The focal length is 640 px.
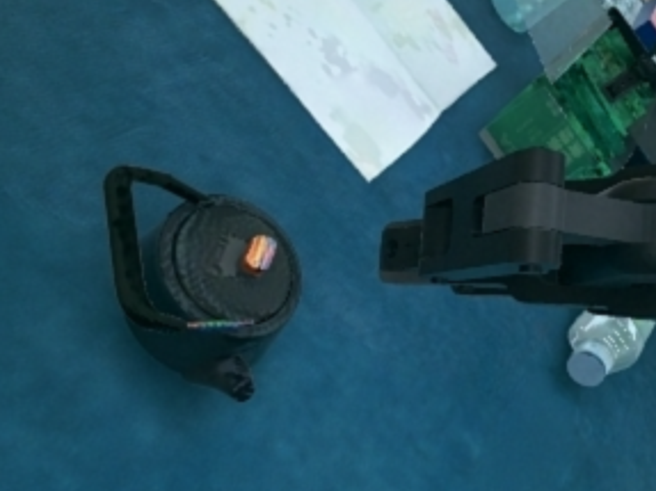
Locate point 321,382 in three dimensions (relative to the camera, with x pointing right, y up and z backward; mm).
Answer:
(-3, -85, -398)

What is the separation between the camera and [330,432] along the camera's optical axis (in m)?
0.387

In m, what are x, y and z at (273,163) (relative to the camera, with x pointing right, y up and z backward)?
(-0.037, 0.057, -0.453)

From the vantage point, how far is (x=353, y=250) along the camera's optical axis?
46.2 cm

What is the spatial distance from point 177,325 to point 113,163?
0.459 feet

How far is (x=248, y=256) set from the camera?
1.067 ft

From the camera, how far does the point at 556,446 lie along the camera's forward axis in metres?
0.501

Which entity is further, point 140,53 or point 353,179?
point 353,179

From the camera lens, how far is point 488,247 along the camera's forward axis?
0.459 feet

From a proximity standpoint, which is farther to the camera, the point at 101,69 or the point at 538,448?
the point at 538,448

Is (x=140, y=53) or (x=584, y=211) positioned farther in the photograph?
(x=140, y=53)

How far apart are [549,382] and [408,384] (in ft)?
0.538

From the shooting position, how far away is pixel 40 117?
36.7 centimetres

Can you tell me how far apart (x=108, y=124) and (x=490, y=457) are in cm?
33.8

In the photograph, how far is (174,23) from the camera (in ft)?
1.492

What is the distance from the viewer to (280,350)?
1.283 ft

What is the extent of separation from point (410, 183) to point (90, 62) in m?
0.255
